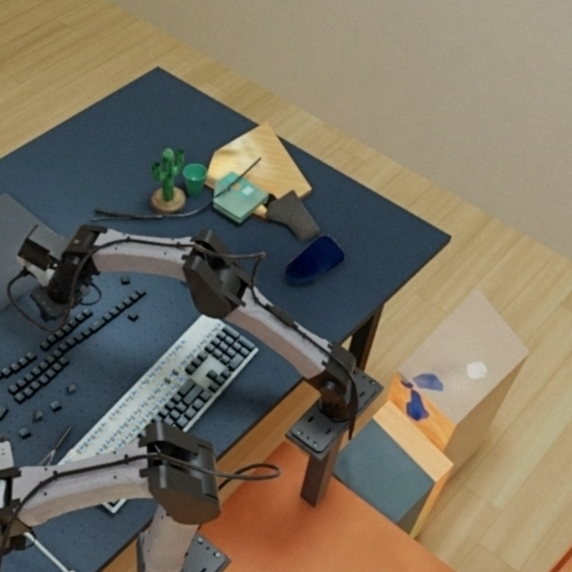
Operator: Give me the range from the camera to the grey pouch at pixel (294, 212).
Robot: Approx. 1.95 m.
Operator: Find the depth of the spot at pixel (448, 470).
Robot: Approx. 2.08 m.
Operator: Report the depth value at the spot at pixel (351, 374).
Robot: Approx. 1.57 m.
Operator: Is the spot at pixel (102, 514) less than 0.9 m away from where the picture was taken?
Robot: No.
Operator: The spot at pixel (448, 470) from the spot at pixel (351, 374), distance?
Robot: Approx. 0.64 m.
